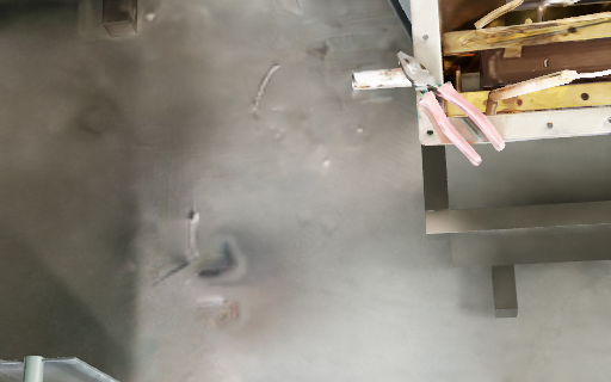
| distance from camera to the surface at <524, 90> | 1.38 m |
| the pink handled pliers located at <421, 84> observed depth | 1.46 m |
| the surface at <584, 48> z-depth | 1.60 m |
